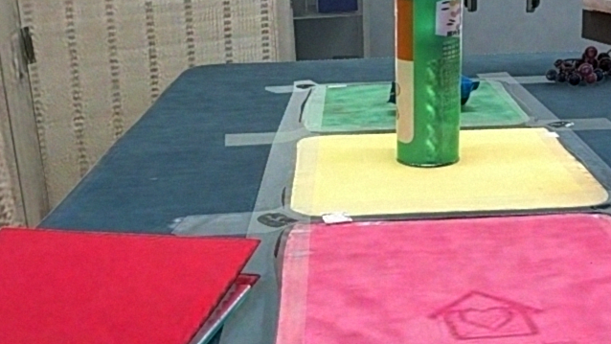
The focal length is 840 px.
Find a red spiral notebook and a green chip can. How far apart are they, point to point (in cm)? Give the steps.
Red spiral notebook: pixel (148, 307), depth: about 54.7 cm
Green chip can: pixel (438, 42), depth: about 81.4 cm
Difference across the image: about 31.9 cm
Depth difference = 81.4 - 54.7 = 26.7 cm
Distance = sqrt(difference across the image^2 + depth difference^2) = sqrt(31.9^2 + 26.7^2) = 41.6 cm
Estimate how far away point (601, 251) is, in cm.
63.7
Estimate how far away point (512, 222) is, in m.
0.705
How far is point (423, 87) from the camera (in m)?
0.830
